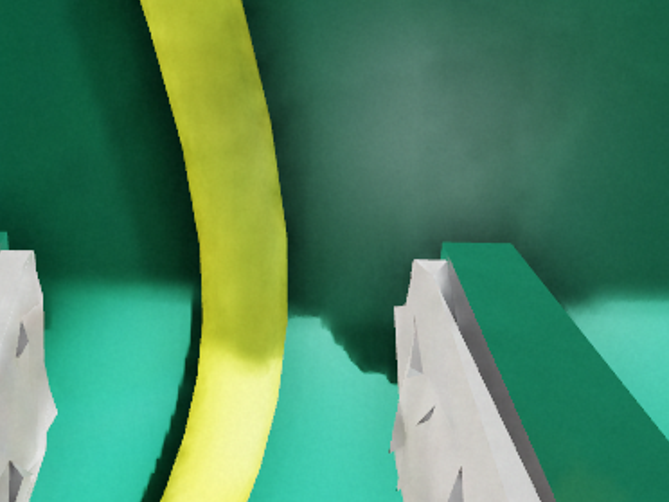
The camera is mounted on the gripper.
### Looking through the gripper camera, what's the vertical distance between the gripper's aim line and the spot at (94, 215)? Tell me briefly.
Target offset 0.007 m up.

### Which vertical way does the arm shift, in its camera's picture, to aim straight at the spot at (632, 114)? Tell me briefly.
Up, as the camera sees it.

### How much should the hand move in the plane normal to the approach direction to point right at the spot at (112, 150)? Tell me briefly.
Move 0.008 m left and 0.012 m up.

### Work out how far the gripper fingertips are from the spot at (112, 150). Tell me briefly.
That's about 0.016 m.

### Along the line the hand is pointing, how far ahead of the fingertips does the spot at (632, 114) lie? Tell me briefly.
Roughly 0.008 m ahead of the tips.

